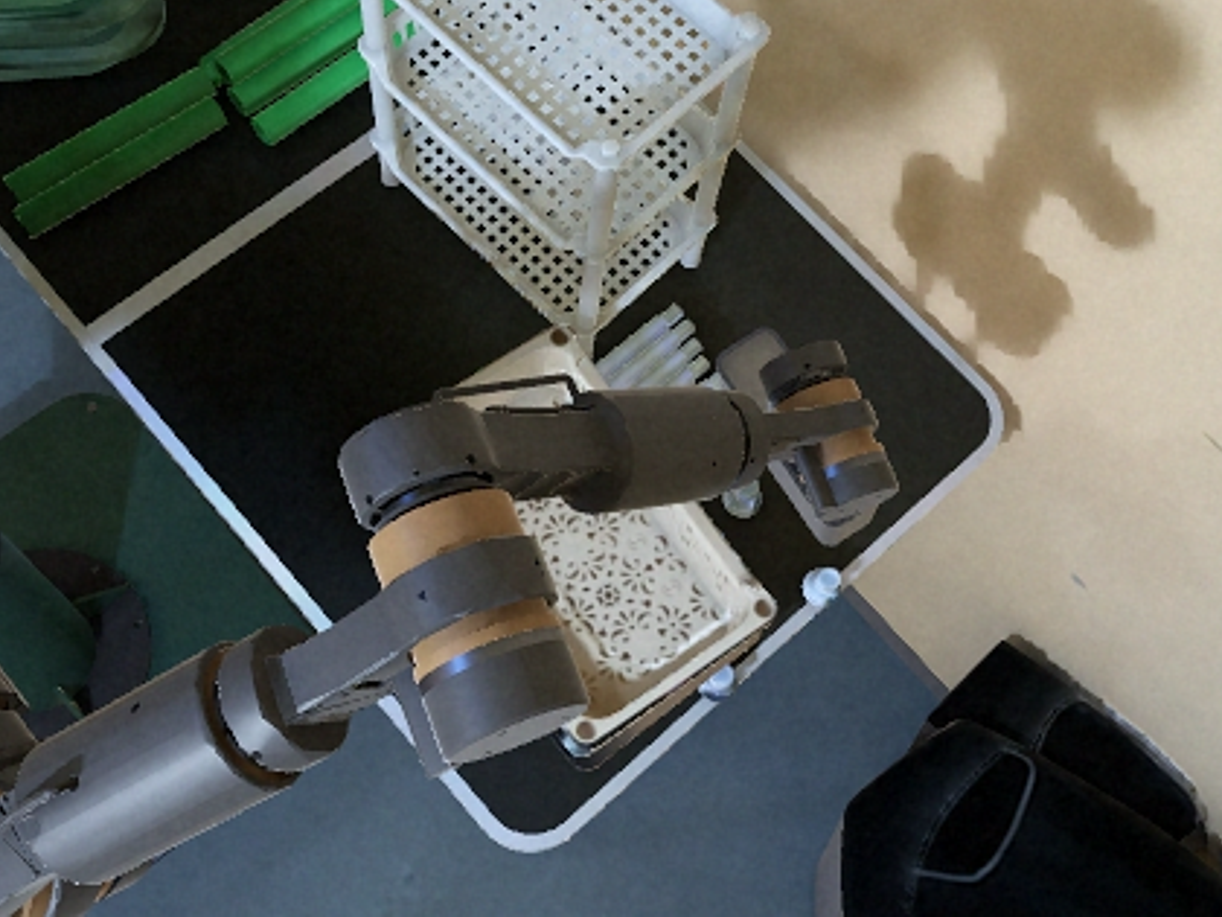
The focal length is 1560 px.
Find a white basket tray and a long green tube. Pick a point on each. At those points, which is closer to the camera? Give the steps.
White basket tray: at (723, 59), depth ≈ 115.5 cm
Long green tube: at (45, 164), depth ≈ 140.4 cm
Compare the depths: 115.5 < 140.4
Closer: white basket tray
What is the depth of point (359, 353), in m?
1.393
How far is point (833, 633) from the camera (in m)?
2.104
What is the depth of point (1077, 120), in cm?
112.8
